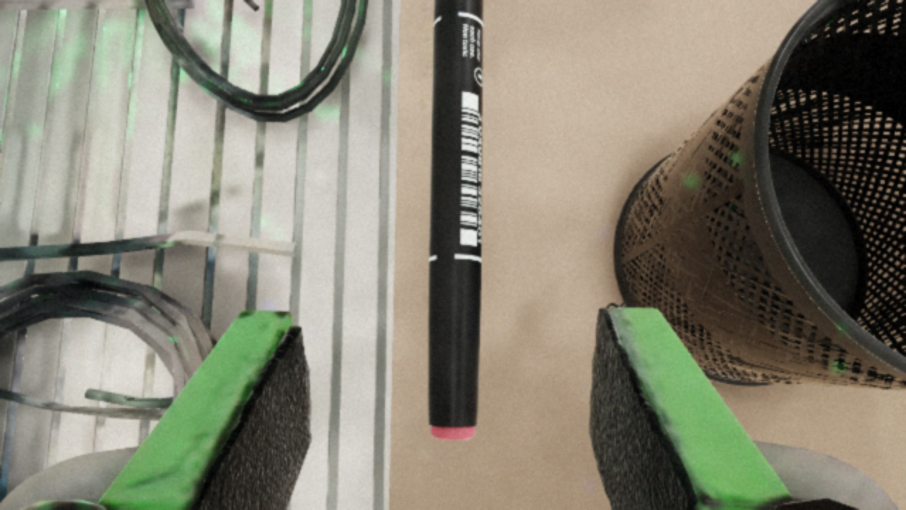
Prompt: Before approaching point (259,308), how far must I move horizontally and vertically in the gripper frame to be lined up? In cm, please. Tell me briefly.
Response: Go 11.0 centimeters left and 10.3 centimeters down.

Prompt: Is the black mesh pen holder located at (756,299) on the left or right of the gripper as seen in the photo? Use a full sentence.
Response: From the hand's current position, the black mesh pen holder located at (756,299) is to the right.

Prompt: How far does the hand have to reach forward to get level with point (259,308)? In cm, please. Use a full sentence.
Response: Projected onto the approach axis, the distance from the fingertips to point (259,308) comes to 23.1 centimeters.

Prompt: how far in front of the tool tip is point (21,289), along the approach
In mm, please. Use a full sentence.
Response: Projected onto the approach axis, the distance from the fingertips to point (21,289) comes to 216 millimeters.

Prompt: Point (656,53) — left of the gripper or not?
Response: no

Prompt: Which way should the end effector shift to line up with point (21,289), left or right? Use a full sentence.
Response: For alignment with point (21,289), the direction of travel is left.

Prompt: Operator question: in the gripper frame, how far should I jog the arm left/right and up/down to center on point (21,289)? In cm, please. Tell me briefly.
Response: Go 23.2 centimeters left and 8.5 centimeters down.

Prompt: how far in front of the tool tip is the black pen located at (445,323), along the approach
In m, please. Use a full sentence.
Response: The fingertips would draw level with the black pen located at (445,323) after a forward move of 0.024 meters.

